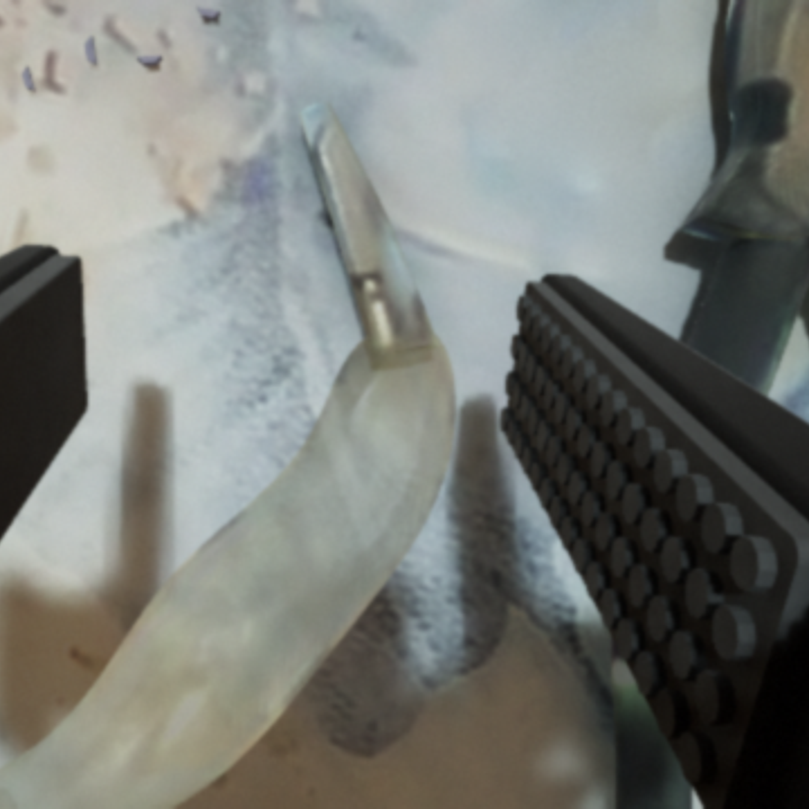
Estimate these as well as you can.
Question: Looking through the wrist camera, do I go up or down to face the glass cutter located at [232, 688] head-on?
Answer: Down.

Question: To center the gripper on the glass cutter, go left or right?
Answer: Left.

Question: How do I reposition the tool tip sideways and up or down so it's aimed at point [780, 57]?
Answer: Right 84 millimeters / up 34 millimeters.

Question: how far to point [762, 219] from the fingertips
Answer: Roughly 89 millimeters.

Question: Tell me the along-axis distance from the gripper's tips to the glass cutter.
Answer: Roughly 19 millimeters.

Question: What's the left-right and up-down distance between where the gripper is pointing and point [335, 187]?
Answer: Right 6 millimeters / up 12 millimeters.

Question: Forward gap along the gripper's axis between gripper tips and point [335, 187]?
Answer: Roughly 56 millimeters.

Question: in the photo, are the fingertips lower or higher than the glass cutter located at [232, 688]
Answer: Higher.

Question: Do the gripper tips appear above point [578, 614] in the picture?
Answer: Yes.

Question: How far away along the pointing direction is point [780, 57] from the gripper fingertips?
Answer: Roughly 55 millimeters.

